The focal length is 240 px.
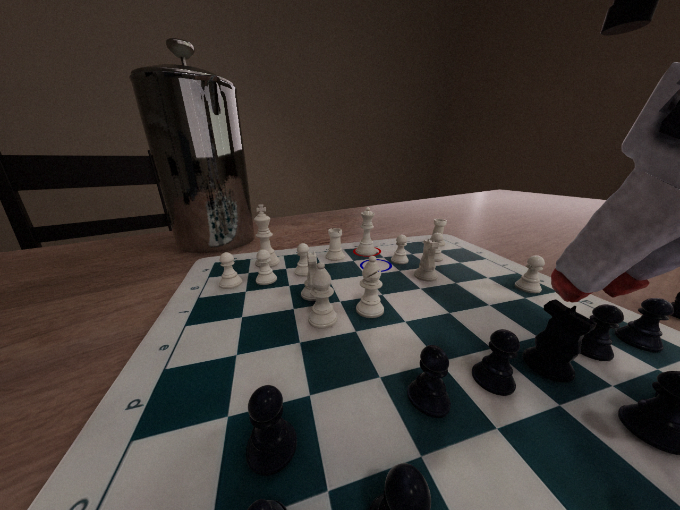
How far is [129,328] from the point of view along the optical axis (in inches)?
6.72

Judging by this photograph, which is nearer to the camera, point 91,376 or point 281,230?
point 91,376

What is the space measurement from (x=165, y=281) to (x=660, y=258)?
339mm

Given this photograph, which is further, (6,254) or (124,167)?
(124,167)

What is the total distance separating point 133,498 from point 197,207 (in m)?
0.26

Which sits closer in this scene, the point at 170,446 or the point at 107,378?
the point at 170,446

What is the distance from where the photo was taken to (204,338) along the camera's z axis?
6.17 inches

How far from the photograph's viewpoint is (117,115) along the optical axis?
1294mm

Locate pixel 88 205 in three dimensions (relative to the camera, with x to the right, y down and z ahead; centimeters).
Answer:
(-142.2, -28.1, 135.0)

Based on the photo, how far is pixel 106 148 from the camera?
4.308 ft

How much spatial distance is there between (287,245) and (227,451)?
0.26 meters

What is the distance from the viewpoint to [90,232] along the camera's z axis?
82.3 centimetres

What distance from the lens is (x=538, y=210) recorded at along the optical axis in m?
0.56

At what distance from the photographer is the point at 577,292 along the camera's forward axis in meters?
0.10

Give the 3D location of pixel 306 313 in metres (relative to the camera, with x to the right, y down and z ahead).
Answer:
(-0.025, 0.045, 0.183)

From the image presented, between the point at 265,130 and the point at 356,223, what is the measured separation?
5.229ft

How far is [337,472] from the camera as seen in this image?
0.296ft
